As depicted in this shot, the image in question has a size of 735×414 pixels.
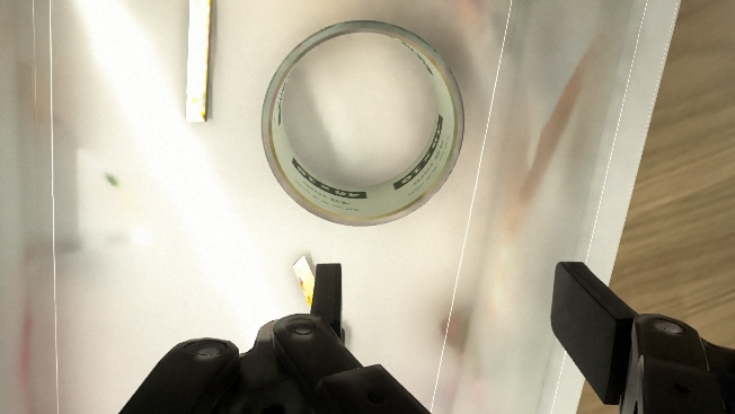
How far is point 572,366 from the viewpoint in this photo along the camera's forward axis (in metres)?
0.217

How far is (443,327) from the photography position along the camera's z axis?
0.318 metres

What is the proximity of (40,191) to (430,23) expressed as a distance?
8.08 inches

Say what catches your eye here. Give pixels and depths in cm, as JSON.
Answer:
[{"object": "grey tape roll", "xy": [404, 201], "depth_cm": 24.9}, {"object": "metal strip", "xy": [197, 89], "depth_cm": 26.5}]

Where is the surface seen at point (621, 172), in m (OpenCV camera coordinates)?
(0.087, -0.012, 0.195)

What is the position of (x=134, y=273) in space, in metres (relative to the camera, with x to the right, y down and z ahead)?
(-0.121, 0.034, 0.298)

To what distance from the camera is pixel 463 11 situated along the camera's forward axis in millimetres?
266

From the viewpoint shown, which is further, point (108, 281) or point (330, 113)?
point (108, 281)

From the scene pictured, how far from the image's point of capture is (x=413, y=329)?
12.48 inches

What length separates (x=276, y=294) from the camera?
12.05 inches

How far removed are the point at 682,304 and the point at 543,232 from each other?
5.77 inches

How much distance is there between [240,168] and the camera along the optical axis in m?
0.284

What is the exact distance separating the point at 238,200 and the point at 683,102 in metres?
0.230

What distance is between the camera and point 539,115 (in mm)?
243

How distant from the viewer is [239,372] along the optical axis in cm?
11.2

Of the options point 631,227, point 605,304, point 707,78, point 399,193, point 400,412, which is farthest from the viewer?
point 631,227

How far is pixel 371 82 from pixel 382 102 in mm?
11

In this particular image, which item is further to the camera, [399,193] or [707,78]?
[707,78]
